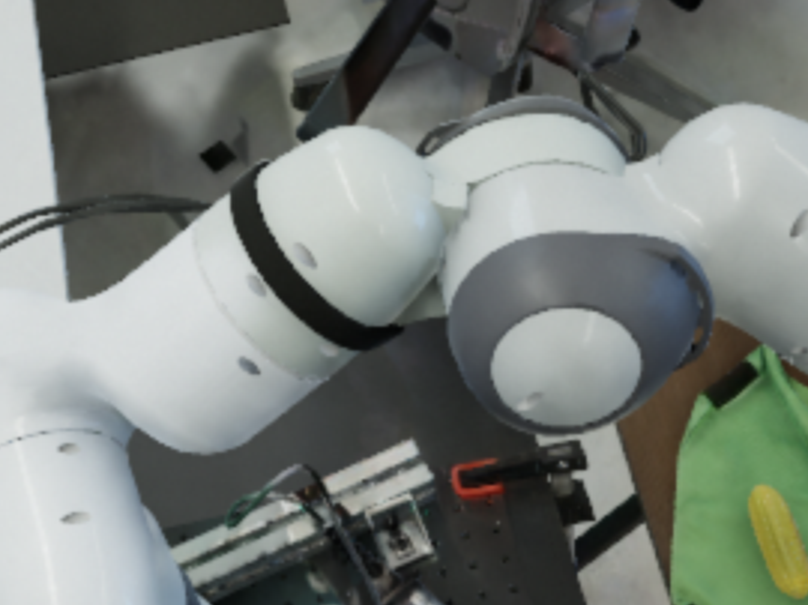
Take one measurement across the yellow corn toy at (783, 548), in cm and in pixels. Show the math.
Actual span ≈ 9.2 cm
Edge pixels: (758, 485), (803, 598)
Apparent span = sqrt((803 - 758)^2 + (598 - 485)^2) = 122 px
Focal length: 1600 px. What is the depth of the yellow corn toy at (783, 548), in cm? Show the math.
Distance = focal length * actual span / apparent span = 1600 * 9.2 / 122 = 120.7 cm
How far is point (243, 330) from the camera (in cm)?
80.8
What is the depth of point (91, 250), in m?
2.455
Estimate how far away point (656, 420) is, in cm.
137.2
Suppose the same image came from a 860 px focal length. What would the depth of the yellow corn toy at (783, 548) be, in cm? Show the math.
Distance = focal length * actual span / apparent span = 860 * 9.2 / 122 = 64.9 cm
